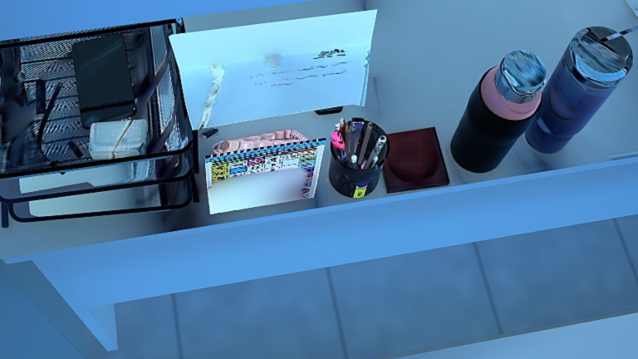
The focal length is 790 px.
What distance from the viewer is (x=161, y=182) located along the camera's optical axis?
3.548ft

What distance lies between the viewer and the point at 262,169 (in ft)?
3.586

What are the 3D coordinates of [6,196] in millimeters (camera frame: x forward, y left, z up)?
(1089, 433, -24)

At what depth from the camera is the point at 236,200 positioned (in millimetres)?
1187

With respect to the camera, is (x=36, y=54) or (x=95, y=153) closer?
(x=95, y=153)

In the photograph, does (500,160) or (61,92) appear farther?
(500,160)

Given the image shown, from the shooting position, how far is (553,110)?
1.181 metres

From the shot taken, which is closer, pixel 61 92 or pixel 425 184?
pixel 61 92

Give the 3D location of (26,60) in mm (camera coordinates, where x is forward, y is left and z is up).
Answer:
(1141, 424, 173)

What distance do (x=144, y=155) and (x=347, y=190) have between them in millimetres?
339

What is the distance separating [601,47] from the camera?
1099mm

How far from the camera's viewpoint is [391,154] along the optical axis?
1.263m

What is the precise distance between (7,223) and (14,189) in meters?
0.098

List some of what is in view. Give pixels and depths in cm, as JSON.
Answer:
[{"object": "desk calendar", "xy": [257, 186], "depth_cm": 114.9}, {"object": "black bottle", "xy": [503, 125], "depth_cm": 111.3}, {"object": "black phone", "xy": [105, 69], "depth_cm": 112.4}, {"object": "dark red-brown coaster", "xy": [424, 162], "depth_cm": 126.0}, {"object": "purple tumbler", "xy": [580, 107], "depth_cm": 114.4}, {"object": "white charger", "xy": [101, 143], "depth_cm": 105.9}]

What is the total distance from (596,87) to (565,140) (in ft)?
0.570

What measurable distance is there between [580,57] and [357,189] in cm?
37.5

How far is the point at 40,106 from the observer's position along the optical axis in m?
1.098

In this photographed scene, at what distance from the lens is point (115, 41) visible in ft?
3.758
